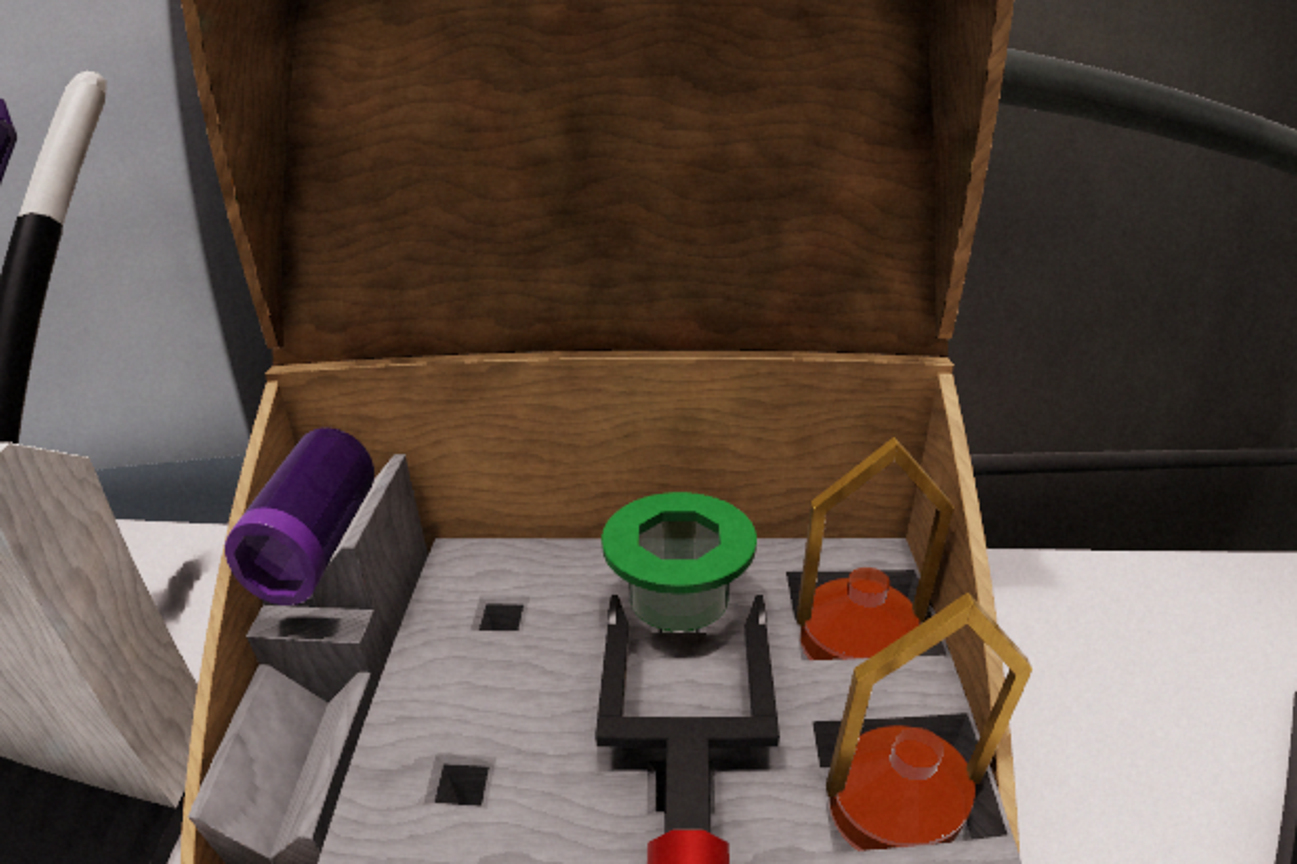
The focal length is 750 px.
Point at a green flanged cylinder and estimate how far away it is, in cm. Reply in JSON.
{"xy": [688, 574], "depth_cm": 19.7}
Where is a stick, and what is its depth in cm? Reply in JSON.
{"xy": [11, 293], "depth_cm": 14.4}
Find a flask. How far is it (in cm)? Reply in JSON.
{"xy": [871, 808], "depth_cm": 17.0}
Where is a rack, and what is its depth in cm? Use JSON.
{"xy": [40, 579], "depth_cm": 14.2}
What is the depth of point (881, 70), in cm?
20.7
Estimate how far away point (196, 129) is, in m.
0.37
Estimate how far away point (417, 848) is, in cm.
15.9
